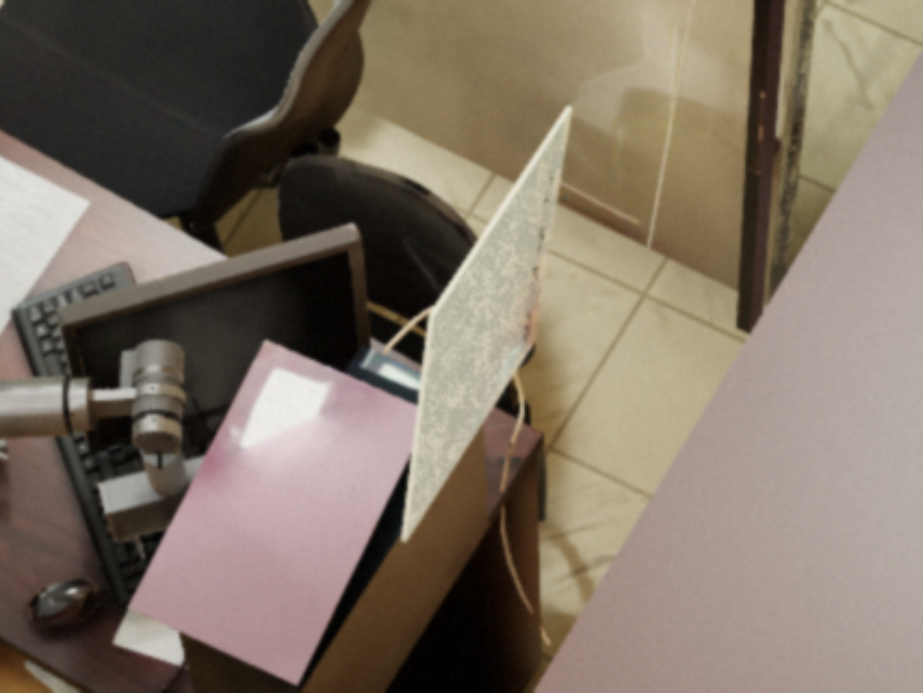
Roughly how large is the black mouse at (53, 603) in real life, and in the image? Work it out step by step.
Real size ≈ 8.7 cm
Opposite edges: (28, 603), (99, 603)
Size in the image = 99 − 28 = 71 px
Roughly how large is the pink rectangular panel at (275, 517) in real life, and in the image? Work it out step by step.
Real size ≈ 36.8 cm
Opposite edges: (212, 647), (345, 374)
Size in the image = √((345 − 212)² + (647 − 374)²) = 304 px
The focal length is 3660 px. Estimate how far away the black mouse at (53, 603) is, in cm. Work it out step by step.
Depth = focal length × real size / size in the image = 3660 × 8.7 / 71 = 448.5 cm
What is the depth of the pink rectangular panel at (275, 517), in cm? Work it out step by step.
Depth = focal length × real size / size in the image = 3660 × 36.8 / 304 = 443.1 cm
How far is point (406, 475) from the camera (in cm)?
424.1
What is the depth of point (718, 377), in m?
5.487
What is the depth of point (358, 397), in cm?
426.3
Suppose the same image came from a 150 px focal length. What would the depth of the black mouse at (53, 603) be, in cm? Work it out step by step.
Depth = focal length × real size / size in the image = 150 × 8.7 / 71 = 18.4 cm
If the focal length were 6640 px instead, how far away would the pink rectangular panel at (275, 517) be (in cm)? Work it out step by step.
Depth = focal length × real size / size in the image = 6640 × 36.8 / 304 = 803.8 cm
